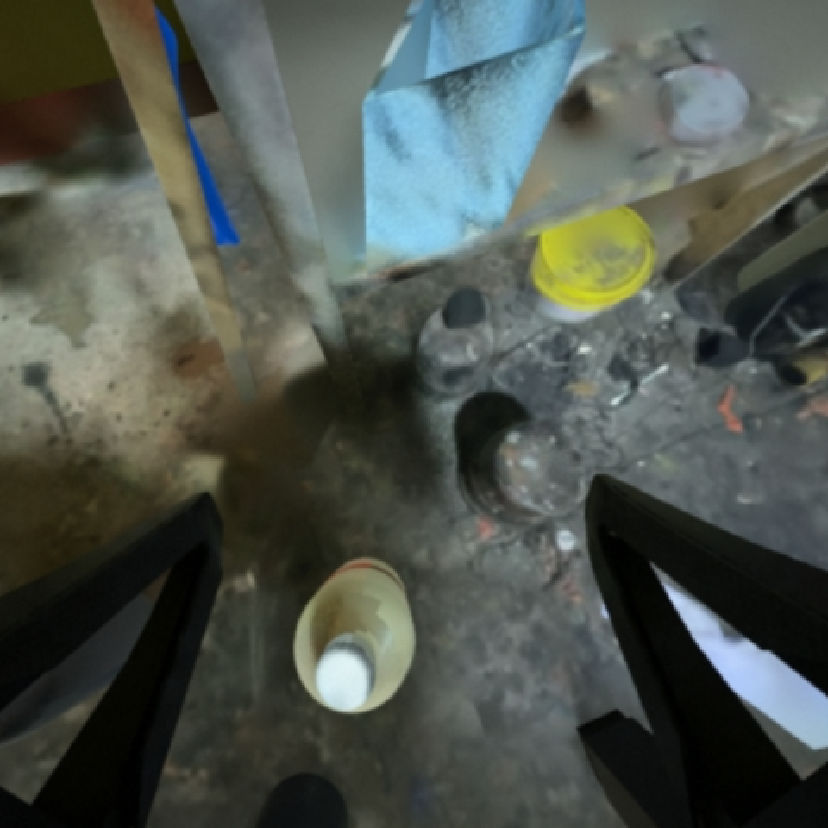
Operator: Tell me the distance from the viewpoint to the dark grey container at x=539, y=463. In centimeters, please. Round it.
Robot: 29 cm
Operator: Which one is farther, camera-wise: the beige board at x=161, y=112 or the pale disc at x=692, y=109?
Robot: the pale disc
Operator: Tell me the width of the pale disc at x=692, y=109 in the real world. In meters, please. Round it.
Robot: 0.04 m
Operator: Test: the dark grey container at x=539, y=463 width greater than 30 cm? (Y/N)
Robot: N
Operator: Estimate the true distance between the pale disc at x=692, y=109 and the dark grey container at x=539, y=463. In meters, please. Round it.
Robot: 0.21 m
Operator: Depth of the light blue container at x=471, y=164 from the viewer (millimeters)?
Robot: 135 mm
